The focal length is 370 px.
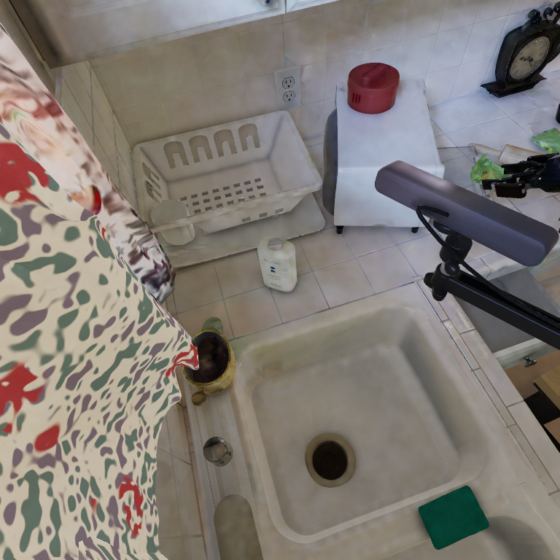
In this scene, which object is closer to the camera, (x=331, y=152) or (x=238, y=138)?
(x=331, y=152)

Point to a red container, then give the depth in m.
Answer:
(370,83), 0.863 m

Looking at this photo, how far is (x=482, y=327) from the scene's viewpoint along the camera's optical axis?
0.980 metres

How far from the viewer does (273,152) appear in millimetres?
1083

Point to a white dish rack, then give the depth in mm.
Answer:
[169, 219], 951 mm

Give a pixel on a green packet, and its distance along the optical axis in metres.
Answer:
[490,168], 0.831 metres

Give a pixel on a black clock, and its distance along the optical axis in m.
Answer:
[518, 70], 1.160 m

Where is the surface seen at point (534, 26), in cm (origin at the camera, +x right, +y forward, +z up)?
(74.0, 108.3, 73.6)

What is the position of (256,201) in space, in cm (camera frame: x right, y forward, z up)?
(-5.5, 86.4, 18.2)

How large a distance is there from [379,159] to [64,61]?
59.1 centimetres

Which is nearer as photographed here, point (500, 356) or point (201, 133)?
point (500, 356)

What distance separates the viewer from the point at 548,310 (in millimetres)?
915

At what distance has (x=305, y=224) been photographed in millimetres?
976

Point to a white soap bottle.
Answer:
[277,262]

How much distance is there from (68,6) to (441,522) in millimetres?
955

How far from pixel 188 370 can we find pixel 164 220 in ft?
1.313

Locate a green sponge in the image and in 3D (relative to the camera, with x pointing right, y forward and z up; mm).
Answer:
(453,516), at (287, 614, -390)

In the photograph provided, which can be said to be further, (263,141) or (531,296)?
(263,141)

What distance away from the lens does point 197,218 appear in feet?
2.792

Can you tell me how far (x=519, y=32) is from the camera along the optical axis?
3.554 ft

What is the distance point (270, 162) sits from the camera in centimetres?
109.9

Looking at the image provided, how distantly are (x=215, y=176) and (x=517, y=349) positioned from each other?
881 mm

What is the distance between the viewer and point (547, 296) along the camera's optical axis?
911mm
